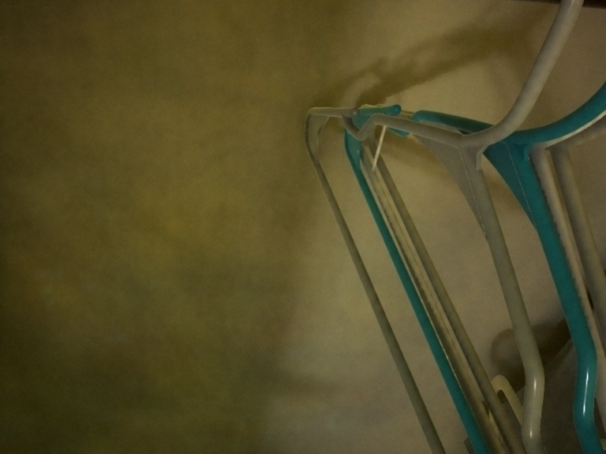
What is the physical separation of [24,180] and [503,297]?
573 millimetres

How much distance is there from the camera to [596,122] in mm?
195

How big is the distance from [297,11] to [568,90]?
0.257 meters

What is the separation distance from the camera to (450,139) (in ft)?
0.706

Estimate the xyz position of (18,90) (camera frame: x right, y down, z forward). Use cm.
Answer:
(-24.3, -11.7, 44.4)

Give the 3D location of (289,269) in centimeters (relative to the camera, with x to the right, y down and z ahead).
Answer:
(-1.6, 5.0, 61.5)

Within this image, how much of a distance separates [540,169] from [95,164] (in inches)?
16.30

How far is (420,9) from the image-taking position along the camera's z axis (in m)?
0.415

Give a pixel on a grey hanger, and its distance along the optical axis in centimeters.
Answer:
(463, 165), 21.0 centimeters

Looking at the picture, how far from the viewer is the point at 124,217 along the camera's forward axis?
54.6 centimetres

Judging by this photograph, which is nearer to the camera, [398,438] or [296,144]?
[296,144]

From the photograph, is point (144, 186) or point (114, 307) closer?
point (144, 186)

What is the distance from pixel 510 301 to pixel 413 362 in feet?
2.018

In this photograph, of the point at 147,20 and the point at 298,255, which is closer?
the point at 147,20

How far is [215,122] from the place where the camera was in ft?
1.559

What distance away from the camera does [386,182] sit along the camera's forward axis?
404 millimetres

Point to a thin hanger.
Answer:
[494, 448]

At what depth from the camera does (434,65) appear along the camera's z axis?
1.473ft

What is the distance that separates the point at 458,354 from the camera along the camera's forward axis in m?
0.289
